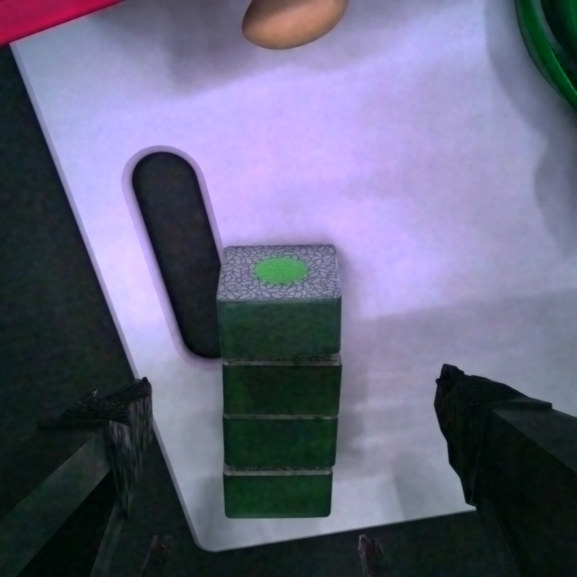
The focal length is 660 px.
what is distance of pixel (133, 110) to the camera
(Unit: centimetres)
19.9 cm
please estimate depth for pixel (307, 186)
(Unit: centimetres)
21.2 cm
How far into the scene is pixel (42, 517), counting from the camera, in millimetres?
96 mm
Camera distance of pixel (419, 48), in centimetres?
19.3 cm
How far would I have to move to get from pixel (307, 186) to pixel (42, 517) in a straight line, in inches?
5.5 in
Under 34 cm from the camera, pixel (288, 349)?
Yes
